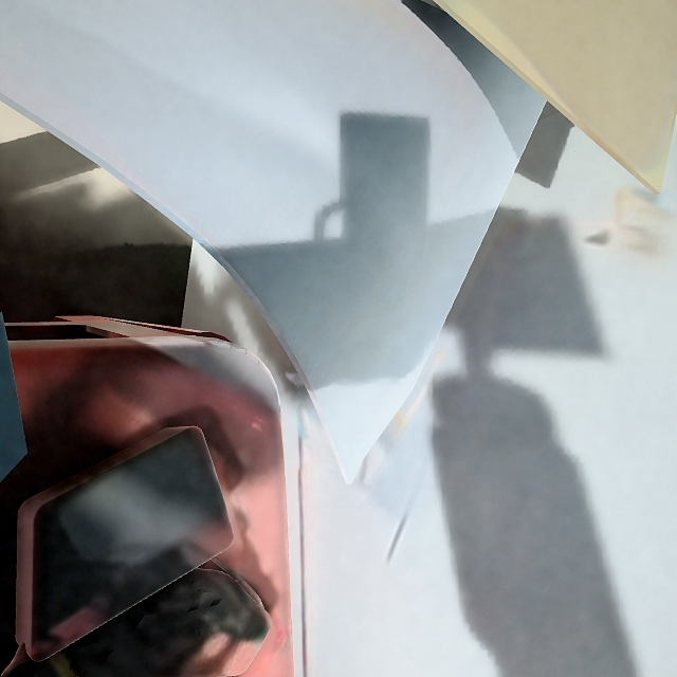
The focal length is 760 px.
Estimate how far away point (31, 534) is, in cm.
34.8
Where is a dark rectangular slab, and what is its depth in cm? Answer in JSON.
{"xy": [73, 588], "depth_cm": 34.7}
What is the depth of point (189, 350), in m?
0.441
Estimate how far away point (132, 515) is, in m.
0.364
